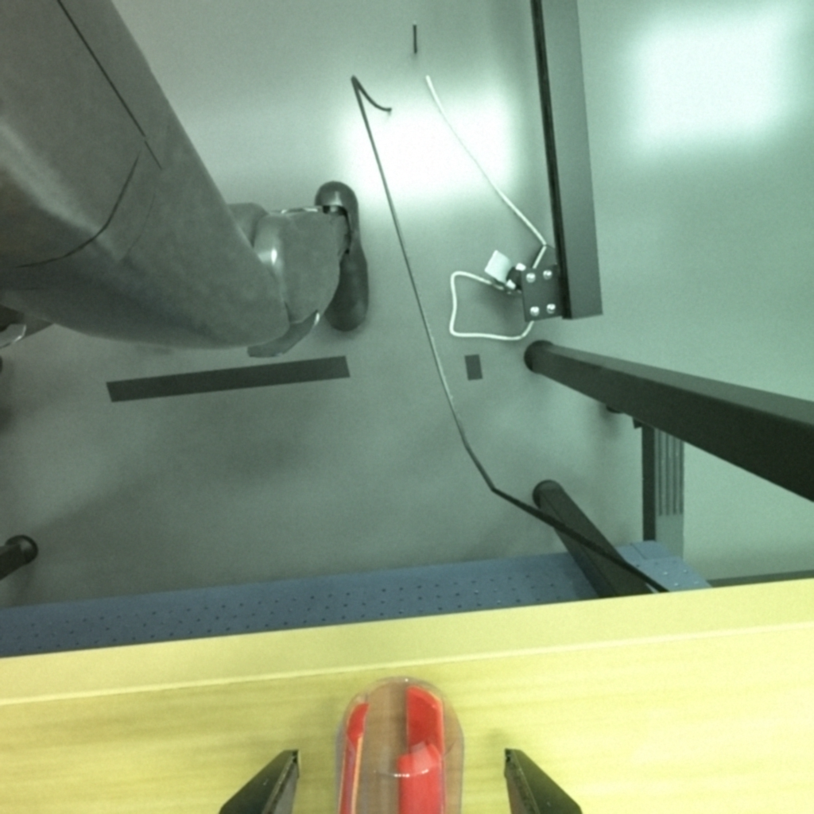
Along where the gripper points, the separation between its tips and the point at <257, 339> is 22.0 cm.
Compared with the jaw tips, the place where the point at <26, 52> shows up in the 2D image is higher.
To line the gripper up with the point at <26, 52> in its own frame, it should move 9.1 cm left and 15.2 cm up.
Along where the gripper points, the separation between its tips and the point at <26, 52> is 4.8 cm.
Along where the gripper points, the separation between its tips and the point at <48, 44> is 5.6 cm.
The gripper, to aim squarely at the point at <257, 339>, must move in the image up.
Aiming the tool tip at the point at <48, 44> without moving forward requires 9.0 cm left and 15.7 cm up.
